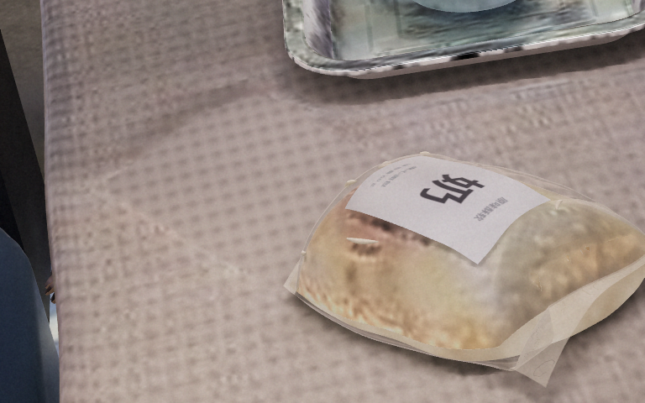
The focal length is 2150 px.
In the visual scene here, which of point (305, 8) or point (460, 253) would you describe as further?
point (305, 8)

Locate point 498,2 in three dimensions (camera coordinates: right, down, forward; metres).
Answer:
(0.082, -0.092, 1.001)

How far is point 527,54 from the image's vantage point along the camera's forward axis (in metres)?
1.003

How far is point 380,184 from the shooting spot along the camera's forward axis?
2.816 ft

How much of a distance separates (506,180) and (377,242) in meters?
0.057

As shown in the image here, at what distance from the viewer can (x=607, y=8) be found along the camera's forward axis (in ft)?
3.361

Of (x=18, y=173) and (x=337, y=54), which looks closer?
(x=337, y=54)

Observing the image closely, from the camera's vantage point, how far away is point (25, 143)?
1500 millimetres

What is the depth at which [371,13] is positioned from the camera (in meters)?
1.053

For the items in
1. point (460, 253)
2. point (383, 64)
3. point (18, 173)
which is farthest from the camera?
point (18, 173)

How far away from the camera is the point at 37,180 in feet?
4.999

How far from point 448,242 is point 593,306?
0.063 meters

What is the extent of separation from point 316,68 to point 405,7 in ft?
0.280

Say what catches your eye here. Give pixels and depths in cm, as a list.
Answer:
- packaged pastry bag (475, 276): 81.8 cm

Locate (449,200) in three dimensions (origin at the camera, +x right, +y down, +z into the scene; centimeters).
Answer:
(5.0, 0.0, 83.8)

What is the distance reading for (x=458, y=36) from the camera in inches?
40.33

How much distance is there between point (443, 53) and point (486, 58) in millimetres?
29

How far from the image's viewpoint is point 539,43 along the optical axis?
3.203 ft
